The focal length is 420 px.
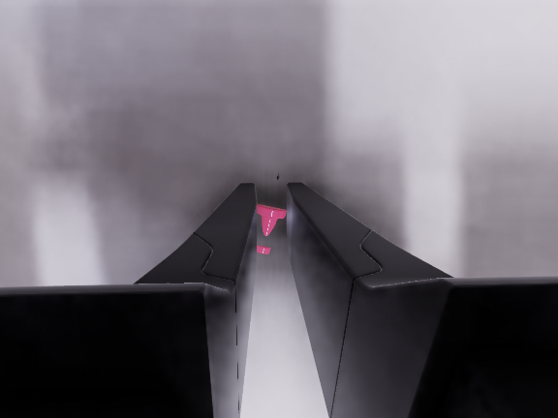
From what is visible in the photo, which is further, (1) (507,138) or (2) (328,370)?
(1) (507,138)

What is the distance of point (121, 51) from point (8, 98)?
0.032 m

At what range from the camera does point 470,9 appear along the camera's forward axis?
0.111 meters

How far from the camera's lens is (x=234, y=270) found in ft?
0.214

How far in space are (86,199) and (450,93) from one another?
0.100m

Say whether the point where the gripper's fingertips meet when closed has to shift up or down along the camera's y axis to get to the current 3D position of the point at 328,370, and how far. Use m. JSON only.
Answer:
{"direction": "down", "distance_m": 0.033}

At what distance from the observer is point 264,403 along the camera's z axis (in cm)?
11.6

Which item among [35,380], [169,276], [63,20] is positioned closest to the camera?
[35,380]

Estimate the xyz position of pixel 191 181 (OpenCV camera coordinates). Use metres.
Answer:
(-0.023, -0.007, 0.109)

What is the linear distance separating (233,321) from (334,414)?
32mm

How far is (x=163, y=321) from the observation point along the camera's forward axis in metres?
0.039

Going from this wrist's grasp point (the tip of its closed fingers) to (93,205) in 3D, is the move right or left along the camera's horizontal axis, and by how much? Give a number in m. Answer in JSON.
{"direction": "left", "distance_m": 0.047}

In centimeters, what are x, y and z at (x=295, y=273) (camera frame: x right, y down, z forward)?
(0.4, 1.6, 10.1)

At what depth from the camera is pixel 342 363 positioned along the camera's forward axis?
0.073 meters

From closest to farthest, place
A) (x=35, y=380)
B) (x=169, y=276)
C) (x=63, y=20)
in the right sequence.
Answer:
(x=35, y=380)
(x=169, y=276)
(x=63, y=20)

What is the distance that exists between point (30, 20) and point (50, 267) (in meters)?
0.064

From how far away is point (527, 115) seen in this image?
115mm

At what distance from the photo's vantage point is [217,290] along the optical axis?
47mm

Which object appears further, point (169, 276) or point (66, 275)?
point (66, 275)

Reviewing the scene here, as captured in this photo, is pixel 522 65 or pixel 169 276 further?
pixel 522 65

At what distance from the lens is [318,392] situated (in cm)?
11.7

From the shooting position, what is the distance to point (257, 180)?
11.0 centimetres

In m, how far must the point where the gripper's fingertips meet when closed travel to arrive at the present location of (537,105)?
0.075

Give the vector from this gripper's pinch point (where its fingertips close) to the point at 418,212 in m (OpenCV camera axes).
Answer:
(0.040, 0.003, 0.001)

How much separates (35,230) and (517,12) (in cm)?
13.9

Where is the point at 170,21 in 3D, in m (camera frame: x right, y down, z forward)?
(-0.028, -0.048, 0.105)
